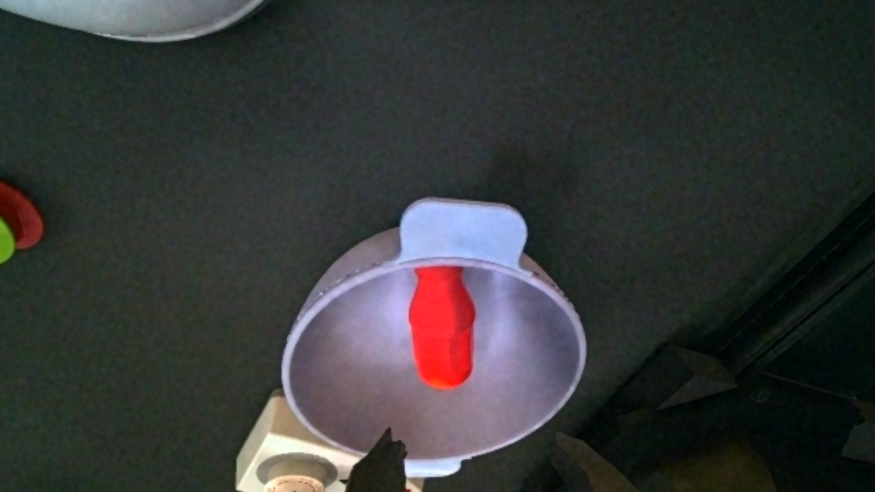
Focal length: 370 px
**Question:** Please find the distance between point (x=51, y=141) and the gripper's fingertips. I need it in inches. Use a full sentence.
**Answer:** The distance from the fingertips to point (x=51, y=141) is 7.4 inches.

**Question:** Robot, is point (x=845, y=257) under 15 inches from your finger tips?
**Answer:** Yes

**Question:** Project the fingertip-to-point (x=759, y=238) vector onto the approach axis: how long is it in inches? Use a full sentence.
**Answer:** Moving straight along its axis, the tool tip reaches the level of point (x=759, y=238) after 3.6 inches.

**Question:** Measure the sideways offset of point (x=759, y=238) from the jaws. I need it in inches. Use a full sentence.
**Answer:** Measured sideways from the fingers, the position of point (x=759, y=238) is 6.1 inches right.

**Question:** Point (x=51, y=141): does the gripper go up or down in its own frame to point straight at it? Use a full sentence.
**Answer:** In the end effector's frame, pointing straight at point (x=51, y=141) requires the gripper to move up.

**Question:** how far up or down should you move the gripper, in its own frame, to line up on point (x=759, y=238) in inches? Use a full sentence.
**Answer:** Measured in the wrist cam image, point (x=759, y=238)'s vertical distance from the end effector's aim line is 1.2 inches up.

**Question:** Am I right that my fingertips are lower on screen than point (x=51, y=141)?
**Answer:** Yes.

